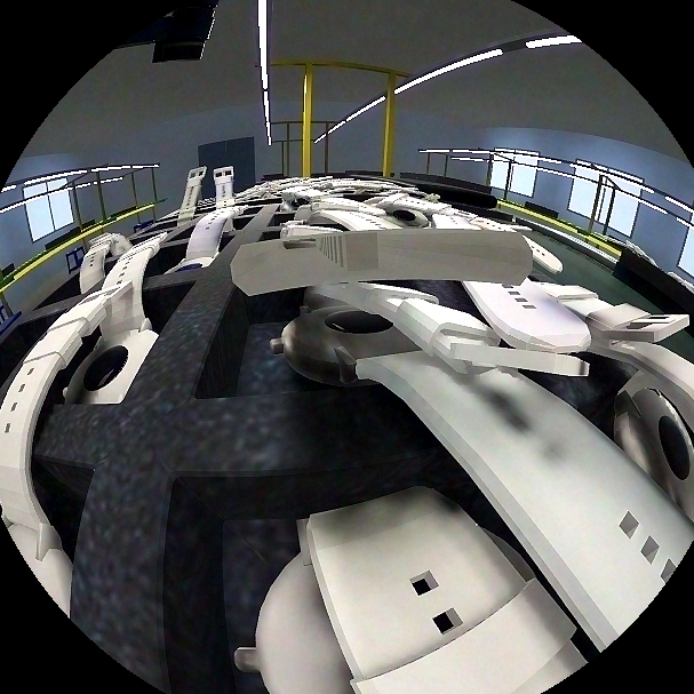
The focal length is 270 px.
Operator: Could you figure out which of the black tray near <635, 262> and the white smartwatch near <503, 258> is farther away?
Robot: The black tray
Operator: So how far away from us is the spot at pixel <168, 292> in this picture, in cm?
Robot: 8.6 cm
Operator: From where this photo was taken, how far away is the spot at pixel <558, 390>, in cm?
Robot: 4.6 cm
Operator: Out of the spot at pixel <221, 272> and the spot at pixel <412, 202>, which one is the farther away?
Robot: The spot at pixel <412, 202>
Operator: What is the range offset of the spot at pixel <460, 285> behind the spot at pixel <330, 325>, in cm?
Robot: 3.5 cm
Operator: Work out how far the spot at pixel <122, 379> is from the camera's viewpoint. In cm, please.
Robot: 5.8 cm
